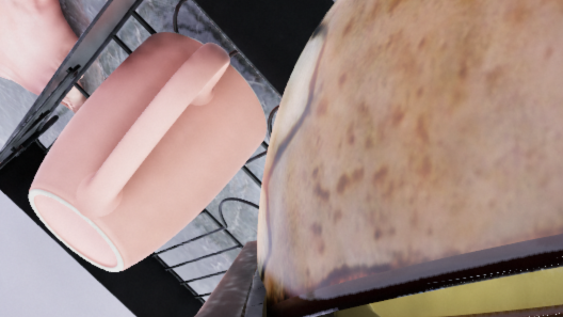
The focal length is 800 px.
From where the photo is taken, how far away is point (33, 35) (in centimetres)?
53.4

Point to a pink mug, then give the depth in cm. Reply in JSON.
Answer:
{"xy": [105, 208], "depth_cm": 36.1}

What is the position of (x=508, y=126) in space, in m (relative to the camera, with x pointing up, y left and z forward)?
(0.003, -0.023, 0.081)

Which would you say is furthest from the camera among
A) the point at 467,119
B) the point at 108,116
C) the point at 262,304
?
the point at 108,116

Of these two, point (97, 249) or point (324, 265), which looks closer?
point (324, 265)

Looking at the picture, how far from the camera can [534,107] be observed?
0.080 meters

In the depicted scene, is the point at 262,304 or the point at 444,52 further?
the point at 262,304

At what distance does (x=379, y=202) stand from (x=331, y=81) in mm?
21

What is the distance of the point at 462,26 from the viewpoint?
0.294 feet

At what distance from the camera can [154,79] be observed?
0.386m

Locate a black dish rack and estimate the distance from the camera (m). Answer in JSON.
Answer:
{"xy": [16, 163], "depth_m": 0.650}

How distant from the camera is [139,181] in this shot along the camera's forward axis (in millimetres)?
367

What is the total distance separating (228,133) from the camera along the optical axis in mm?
394

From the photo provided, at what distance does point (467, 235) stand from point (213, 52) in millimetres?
285

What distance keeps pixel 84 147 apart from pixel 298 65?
0.864 feet

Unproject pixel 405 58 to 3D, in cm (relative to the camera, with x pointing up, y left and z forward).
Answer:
(1.2, -1.5, 9.4)

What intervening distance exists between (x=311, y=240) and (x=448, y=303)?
0.096 metres

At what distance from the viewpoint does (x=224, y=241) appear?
0.637m

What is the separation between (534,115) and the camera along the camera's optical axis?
3.15 inches
